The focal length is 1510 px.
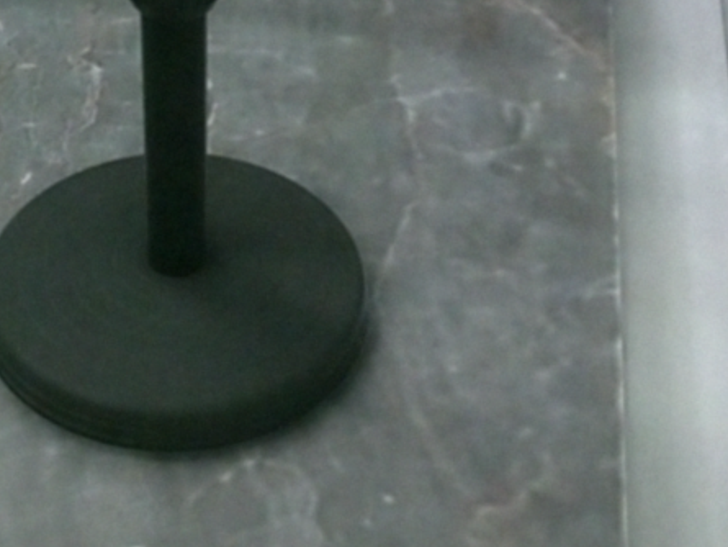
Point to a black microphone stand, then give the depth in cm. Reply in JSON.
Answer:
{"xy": [270, 279], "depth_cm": 42.8}

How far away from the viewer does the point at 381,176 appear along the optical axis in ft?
1.619

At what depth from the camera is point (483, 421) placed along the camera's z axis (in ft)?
1.380

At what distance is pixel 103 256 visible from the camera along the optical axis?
429mm

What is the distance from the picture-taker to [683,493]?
41.1 centimetres

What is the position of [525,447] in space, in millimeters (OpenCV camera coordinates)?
(44, 48, 415)

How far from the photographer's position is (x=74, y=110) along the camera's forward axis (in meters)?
0.506

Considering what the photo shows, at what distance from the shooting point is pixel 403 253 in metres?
0.468

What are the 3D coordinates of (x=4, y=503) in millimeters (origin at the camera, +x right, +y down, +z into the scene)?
(-92, 59, 389)

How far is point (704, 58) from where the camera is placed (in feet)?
1.843

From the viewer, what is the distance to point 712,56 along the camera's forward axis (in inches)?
22.16
